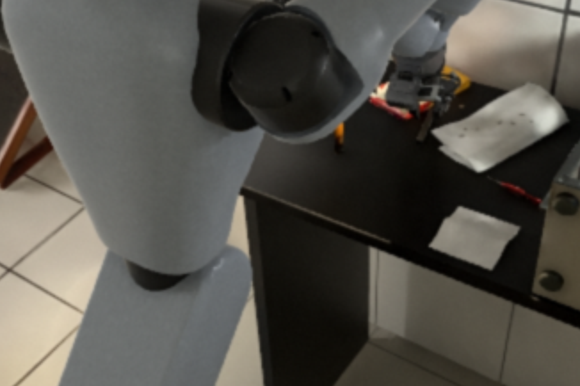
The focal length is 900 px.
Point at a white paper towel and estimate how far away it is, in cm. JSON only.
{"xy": [527, 120], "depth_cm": 139.5}
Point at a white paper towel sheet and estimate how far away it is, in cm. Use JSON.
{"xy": [452, 239], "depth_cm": 125.2}
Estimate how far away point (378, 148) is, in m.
1.435
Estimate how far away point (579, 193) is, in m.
1.036
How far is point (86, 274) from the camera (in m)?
2.414
